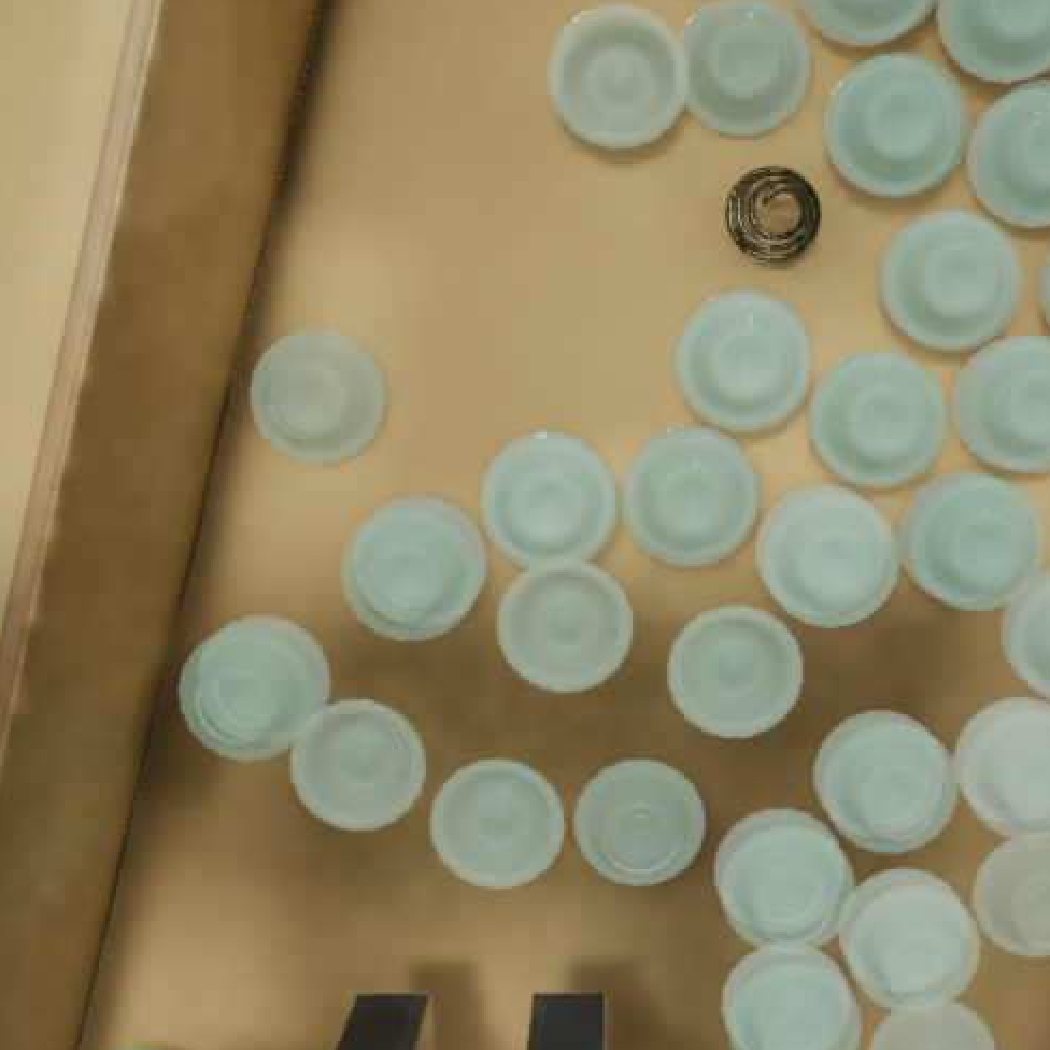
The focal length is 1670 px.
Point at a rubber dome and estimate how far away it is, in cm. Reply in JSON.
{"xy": [431, 592], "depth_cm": 16.1}
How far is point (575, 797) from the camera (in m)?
0.17
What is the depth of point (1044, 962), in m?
0.18
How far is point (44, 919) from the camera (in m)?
0.16
